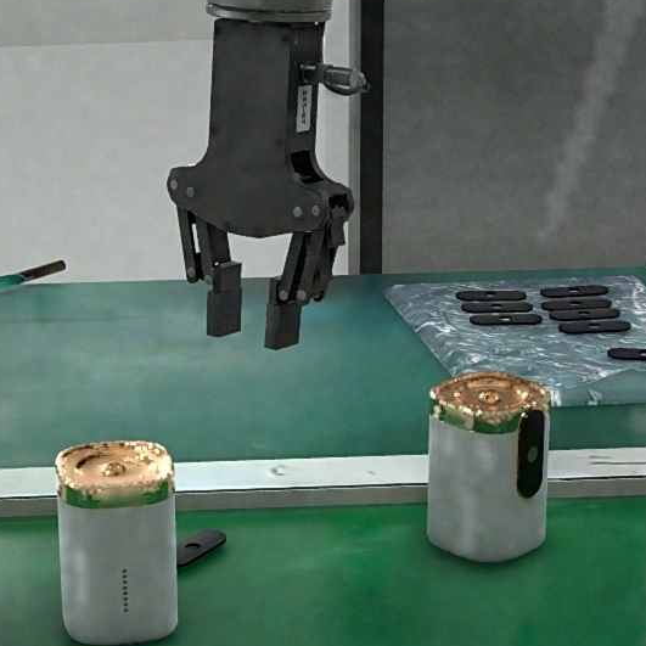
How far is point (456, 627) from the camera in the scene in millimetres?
968

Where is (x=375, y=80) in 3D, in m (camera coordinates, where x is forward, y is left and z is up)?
(1.455, -0.034, 0.156)

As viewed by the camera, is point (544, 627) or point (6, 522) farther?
point (6, 522)

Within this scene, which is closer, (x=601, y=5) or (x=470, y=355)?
(x=470, y=355)

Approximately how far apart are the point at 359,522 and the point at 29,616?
0.18 m

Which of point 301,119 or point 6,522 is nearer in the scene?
point 301,119

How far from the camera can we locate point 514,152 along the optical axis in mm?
1481

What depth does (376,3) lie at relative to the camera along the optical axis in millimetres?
1438

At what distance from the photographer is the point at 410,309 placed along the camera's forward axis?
1334mm

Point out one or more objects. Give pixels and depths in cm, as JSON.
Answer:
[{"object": "white canister", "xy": [124, 606], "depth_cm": 94.2}, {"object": "black oval cover plate", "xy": [212, 538], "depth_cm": 104.4}]

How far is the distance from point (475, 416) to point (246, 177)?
14.9 cm

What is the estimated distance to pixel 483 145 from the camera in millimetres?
1477

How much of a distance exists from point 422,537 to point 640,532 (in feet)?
0.34

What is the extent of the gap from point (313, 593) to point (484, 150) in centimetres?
54.5

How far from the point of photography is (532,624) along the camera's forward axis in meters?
0.97

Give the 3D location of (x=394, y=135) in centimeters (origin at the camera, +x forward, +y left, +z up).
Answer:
(146.9, -4.7, 12.2)

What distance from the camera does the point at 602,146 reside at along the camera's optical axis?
4.876 feet

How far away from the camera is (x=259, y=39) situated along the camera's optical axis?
998 millimetres
